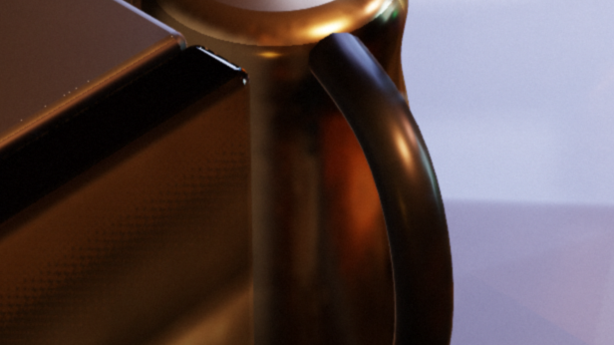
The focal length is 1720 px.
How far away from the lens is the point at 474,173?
968mm

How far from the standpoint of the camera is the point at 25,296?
496mm

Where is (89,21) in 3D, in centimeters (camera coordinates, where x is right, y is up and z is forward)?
(-7.0, 4.8, 55.1)

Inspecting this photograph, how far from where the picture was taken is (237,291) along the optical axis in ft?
1.911

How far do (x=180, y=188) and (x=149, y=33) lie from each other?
53mm

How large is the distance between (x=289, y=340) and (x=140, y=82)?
27.7 centimetres

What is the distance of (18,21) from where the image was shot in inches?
21.69

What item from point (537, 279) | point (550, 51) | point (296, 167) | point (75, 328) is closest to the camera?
point (75, 328)

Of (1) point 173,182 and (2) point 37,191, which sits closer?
(2) point 37,191

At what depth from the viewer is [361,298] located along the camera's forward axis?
0.783 m

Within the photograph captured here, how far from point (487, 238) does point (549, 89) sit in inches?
5.58

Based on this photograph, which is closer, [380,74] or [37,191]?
[37,191]

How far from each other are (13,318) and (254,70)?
0.768 feet

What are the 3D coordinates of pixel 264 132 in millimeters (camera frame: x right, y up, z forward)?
(-18, 17, 728)

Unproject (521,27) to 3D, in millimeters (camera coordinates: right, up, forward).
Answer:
(134, 91, 1077)

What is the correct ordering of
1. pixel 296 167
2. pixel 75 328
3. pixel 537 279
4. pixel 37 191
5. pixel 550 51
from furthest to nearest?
pixel 550 51
pixel 537 279
pixel 296 167
pixel 75 328
pixel 37 191

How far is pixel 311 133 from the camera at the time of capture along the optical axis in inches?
28.79

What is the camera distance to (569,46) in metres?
1.062

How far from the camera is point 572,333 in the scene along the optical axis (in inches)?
34.32

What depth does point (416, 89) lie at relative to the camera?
1.028m

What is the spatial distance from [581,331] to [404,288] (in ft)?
0.701

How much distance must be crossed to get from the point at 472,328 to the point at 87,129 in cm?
40.5
